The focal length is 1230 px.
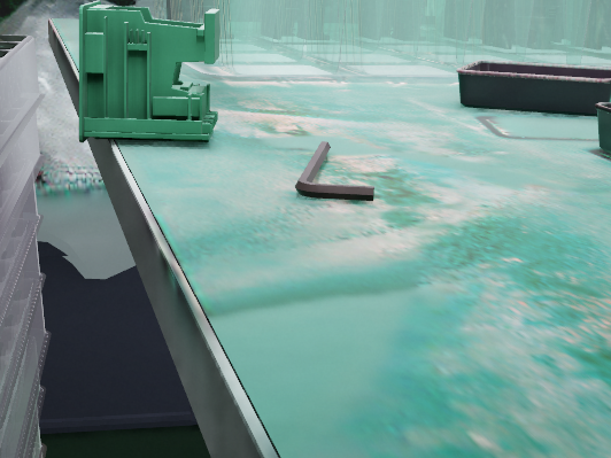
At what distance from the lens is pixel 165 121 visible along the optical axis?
1.742 feet

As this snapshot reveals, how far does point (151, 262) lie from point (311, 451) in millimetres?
175

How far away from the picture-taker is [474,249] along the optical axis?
36.9 cm

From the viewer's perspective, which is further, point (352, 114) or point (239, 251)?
point (352, 114)

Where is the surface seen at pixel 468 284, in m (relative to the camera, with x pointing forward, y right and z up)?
(0.332, 0.044, -0.015)

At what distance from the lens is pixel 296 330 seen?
28.8 centimetres

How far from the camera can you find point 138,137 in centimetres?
53.3

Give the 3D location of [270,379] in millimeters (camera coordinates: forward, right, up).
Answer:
(255, -7, -31)

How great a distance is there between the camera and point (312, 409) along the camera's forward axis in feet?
0.786

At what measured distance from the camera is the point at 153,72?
0.535m

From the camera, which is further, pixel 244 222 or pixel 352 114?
pixel 352 114

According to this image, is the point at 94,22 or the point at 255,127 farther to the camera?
the point at 255,127

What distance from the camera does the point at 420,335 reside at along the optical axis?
287 millimetres

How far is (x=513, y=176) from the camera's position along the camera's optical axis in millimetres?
491

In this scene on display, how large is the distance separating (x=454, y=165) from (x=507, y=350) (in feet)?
0.780

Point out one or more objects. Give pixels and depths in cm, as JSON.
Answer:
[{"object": "green boxy component", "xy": [129, 39], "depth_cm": 53.2}]

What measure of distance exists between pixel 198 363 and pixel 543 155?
0.290 metres

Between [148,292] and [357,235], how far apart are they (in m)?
0.070
